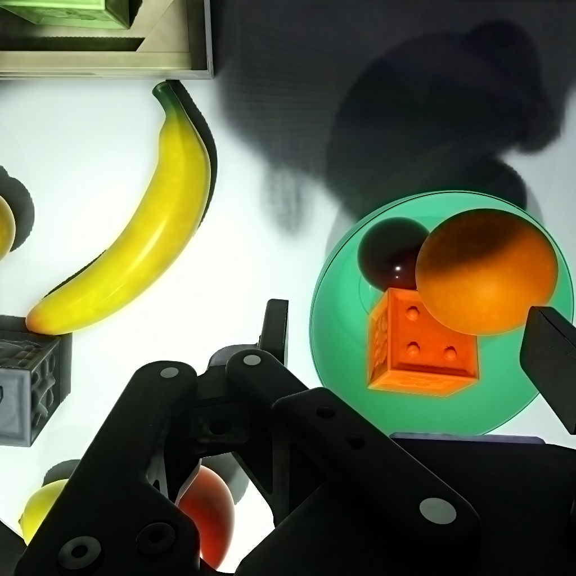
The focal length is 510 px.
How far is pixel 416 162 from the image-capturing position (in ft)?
1.118

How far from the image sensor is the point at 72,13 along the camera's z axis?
0.272 m

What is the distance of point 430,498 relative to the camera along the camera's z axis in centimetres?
7.4

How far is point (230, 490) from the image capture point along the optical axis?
40.5 centimetres

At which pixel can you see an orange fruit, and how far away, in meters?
(495, 287), 0.244 meters

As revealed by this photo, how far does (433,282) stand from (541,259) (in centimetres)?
5.2

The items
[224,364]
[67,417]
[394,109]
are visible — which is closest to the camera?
[224,364]

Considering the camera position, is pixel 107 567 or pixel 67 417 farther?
pixel 67 417

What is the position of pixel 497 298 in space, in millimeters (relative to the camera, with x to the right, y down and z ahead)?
(101, 5, 246)

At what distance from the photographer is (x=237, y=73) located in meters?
0.317

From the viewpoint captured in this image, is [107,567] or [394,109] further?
[394,109]

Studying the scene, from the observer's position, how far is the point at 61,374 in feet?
1.202

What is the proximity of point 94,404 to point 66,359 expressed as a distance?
4.0cm

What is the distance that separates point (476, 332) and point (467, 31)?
0.193m

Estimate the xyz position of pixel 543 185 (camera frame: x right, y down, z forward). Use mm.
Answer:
(176, -71, 352)

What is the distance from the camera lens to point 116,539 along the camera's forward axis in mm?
72

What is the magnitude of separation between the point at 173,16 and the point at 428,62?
0.161m

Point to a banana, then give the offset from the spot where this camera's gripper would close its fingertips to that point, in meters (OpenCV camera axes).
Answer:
(122, 278), offset (-0.140, -0.017, 0.141)

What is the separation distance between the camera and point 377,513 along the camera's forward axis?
0.074m
